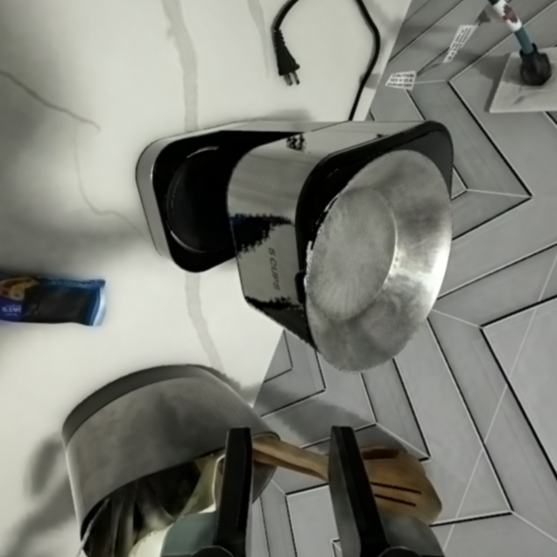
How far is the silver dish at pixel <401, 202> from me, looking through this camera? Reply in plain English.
It's roughly 26.6 cm from the lens.
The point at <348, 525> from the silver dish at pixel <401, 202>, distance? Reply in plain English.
I get 20.7 cm.
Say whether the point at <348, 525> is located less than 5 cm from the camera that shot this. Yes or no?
No.
